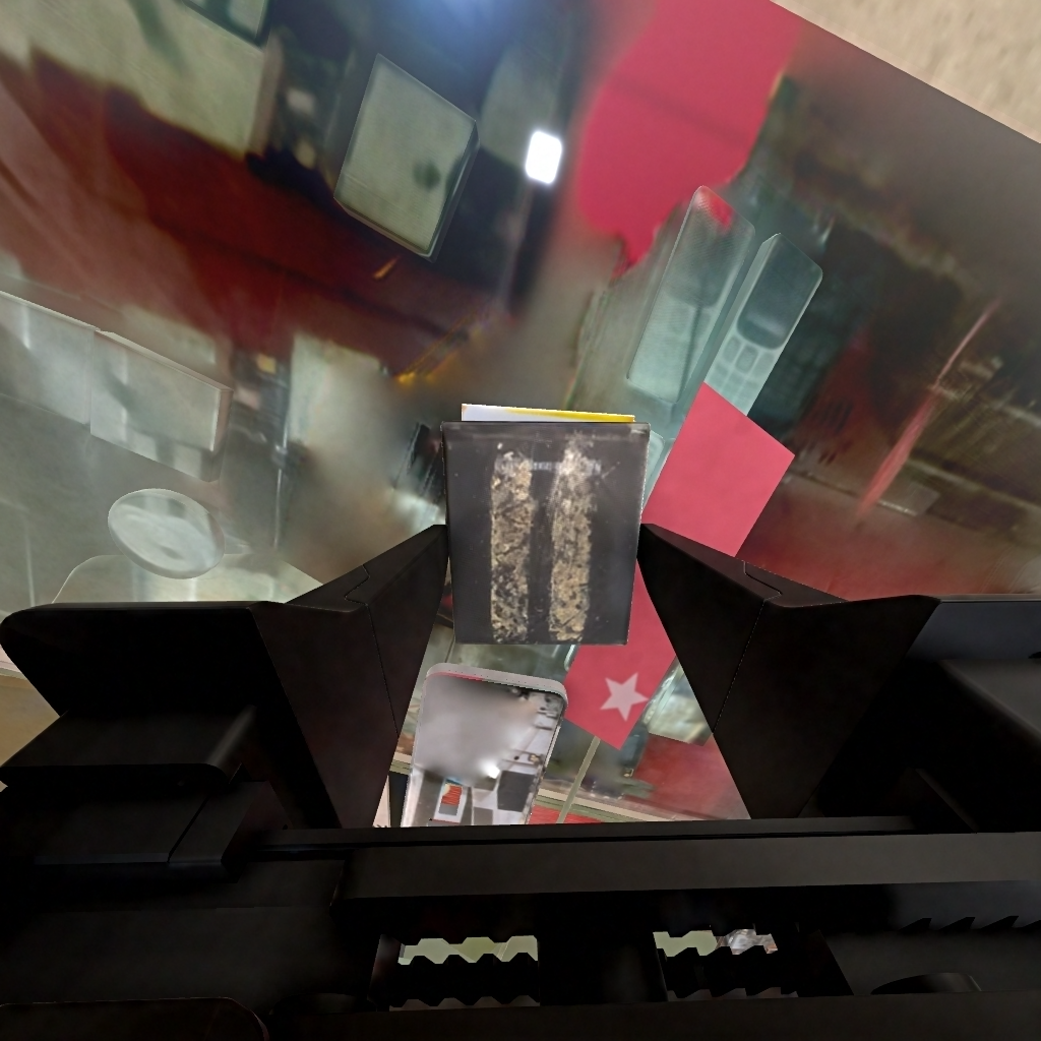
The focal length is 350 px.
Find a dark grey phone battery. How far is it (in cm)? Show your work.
Pixel: (528, 535)
Edges: (544, 644), (545, 421)
Size in the image = sqrt((545 - 544)^2 + (644 - 421)^2) = 223 px
True size ≈ 7.4 cm
Depth = focal length * true size / size in the image = 350 * 7.4 / 223 = 11.6 cm
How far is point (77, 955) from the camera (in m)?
0.032
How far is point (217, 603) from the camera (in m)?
0.039
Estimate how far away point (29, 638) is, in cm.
3.9
